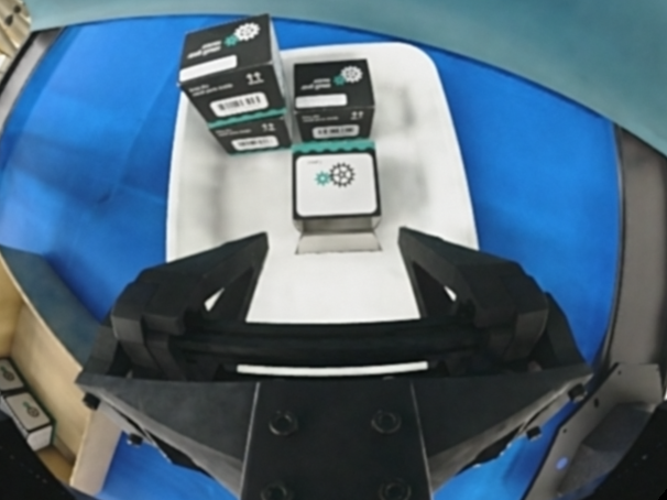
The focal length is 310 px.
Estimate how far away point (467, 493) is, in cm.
17.4
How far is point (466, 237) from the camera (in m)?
0.196
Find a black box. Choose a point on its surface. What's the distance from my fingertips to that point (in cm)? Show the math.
Where the fingertips would meet: at (333, 240), depth ≈ 16.1 cm
Black box: at (323, 218), depth ≈ 19.6 cm
Ahead = object depth − fingertip depth = 19.6 − 16.1 = 3.5 cm
Right of the fingertips ≈ -0.6 cm
Down from the fingertips ≈ -1.0 cm
Total distance = √(ahead² + right² + down²) = √(3.5² + (-0.6)² + (-1.0)²) = 3.7 cm
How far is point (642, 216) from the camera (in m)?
0.228
